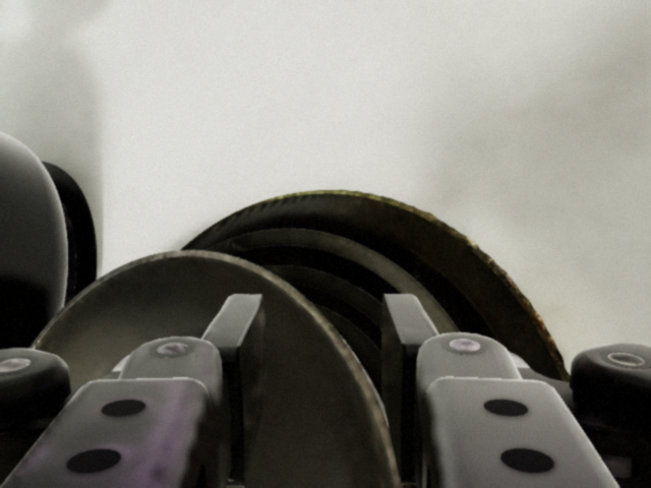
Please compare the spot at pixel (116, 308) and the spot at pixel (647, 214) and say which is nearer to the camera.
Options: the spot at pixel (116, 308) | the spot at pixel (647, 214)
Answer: the spot at pixel (647, 214)
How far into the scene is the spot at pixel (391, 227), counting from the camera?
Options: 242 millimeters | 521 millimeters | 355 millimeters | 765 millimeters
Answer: 242 millimeters
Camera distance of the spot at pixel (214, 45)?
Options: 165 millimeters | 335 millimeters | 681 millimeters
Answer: 335 millimeters
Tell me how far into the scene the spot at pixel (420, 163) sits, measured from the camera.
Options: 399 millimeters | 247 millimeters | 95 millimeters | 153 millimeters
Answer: 247 millimeters
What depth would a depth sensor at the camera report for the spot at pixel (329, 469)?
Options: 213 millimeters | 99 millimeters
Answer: 213 millimeters
